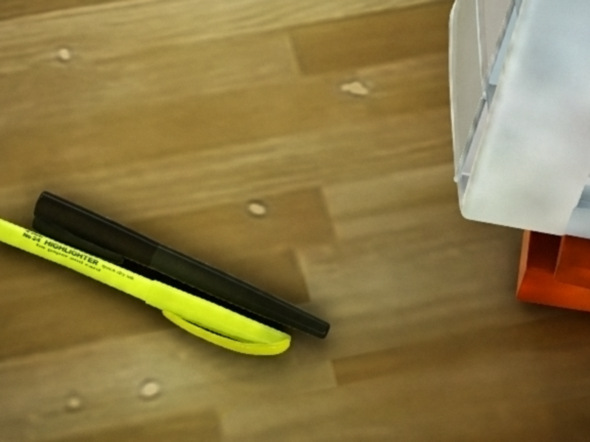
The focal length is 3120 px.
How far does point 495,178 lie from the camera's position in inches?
49.77

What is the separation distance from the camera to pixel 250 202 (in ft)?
4.446

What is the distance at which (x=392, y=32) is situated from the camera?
1398mm

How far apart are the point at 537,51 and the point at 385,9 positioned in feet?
0.797

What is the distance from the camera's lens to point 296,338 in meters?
1.328

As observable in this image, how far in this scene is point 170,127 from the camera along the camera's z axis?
1.368 metres

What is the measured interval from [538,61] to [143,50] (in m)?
0.264

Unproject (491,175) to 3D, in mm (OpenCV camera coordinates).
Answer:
(79, -18, 1262)

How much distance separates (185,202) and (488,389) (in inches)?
6.08

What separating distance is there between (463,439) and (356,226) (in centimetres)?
10.8

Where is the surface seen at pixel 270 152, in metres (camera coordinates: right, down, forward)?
(-0.011, -0.030, 1.367)

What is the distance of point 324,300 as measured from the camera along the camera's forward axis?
4.387 ft

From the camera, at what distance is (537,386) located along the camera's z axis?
4.353 feet

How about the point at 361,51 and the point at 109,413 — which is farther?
the point at 361,51

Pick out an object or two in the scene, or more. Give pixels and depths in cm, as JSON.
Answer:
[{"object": "black pen", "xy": [120, 238], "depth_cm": 132.9}, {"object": "orange-red block", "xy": [574, 276], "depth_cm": 130.3}]

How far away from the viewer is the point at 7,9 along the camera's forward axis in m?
1.388

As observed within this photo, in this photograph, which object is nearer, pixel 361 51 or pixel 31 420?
pixel 31 420
